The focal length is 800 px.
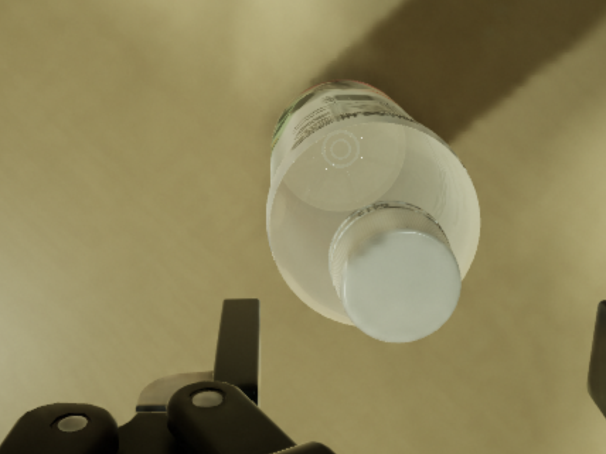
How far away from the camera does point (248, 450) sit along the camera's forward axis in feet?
0.341

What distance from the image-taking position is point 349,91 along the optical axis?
334mm

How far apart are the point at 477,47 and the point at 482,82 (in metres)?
0.017

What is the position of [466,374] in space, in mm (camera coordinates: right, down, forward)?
(87, 78, 428)

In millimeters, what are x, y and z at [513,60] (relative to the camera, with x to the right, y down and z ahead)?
(101, -80, 385)

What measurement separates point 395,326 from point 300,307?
222mm

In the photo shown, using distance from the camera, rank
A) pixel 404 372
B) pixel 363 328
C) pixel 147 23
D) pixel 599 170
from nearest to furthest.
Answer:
1. pixel 363 328
2. pixel 147 23
3. pixel 599 170
4. pixel 404 372

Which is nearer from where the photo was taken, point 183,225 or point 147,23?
point 147,23

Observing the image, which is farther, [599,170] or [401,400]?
[401,400]

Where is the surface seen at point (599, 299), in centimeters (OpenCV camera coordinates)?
(15.4, 3.8, 41.9)

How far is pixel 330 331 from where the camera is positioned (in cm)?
41.9

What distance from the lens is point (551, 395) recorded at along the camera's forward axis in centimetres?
43.2

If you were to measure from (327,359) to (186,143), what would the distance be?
13.5cm

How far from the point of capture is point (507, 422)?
43.6cm

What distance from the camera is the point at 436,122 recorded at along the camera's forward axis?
1.287ft

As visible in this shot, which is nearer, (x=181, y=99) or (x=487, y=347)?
(x=181, y=99)

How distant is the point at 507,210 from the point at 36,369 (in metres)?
0.257

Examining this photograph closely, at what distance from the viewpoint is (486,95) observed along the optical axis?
1.278 ft

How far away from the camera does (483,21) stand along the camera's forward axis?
38.0 cm

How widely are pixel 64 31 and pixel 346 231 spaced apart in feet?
0.756

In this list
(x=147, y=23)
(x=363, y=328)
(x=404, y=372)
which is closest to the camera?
(x=363, y=328)

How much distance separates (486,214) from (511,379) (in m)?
0.093

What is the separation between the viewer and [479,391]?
0.431 metres
